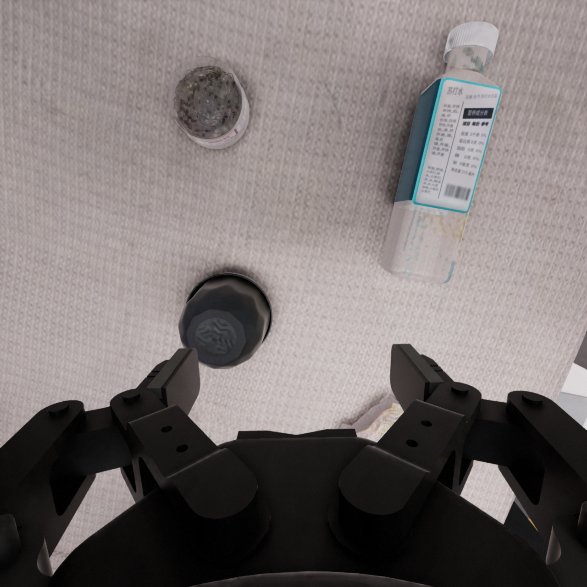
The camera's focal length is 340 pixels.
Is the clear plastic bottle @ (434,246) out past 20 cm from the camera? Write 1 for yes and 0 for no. 1
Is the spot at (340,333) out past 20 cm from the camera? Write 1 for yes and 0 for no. 1
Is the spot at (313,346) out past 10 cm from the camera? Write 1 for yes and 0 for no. 1
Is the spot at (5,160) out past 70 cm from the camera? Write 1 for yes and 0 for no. 0
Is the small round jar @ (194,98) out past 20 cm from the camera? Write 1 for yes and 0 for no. 1
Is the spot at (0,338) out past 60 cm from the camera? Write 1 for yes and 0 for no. 0
